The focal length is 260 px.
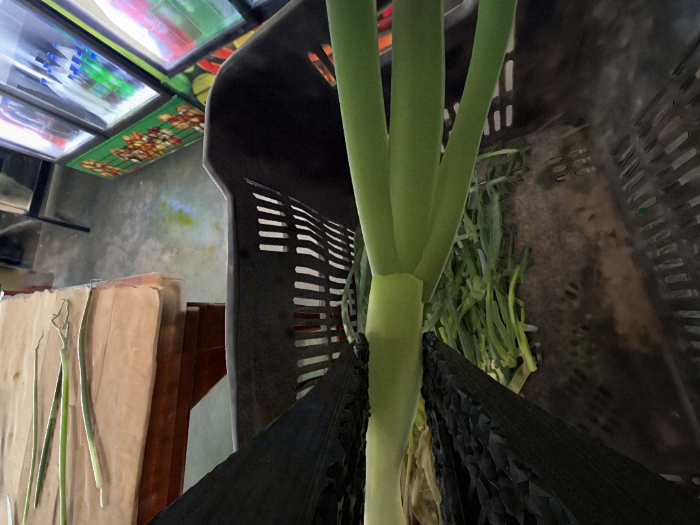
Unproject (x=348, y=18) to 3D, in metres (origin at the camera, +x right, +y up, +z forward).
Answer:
(0.001, 0.055, 0.059)

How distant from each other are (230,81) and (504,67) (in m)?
0.293

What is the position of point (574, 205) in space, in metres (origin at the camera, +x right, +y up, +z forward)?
(0.319, 0.080, 0.331)

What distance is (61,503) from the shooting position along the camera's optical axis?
46.8cm

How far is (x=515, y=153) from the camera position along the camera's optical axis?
0.377m

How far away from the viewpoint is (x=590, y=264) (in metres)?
0.313

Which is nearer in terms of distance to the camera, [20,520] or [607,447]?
[607,447]

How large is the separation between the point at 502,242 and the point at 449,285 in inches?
4.26

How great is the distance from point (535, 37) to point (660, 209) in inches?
8.58

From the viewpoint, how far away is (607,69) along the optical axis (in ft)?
0.846

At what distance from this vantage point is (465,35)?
0.243 meters

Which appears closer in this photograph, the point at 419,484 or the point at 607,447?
the point at 607,447

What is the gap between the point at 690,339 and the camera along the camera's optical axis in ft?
0.758

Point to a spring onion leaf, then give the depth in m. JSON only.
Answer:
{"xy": [66, 377], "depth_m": 0.535}

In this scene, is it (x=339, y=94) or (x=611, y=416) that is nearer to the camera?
(x=339, y=94)

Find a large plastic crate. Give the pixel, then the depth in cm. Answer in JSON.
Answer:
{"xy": [629, 56], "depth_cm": 22.3}

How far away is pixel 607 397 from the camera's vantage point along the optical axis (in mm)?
285

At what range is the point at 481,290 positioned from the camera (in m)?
0.362

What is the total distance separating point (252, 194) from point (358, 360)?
0.863ft
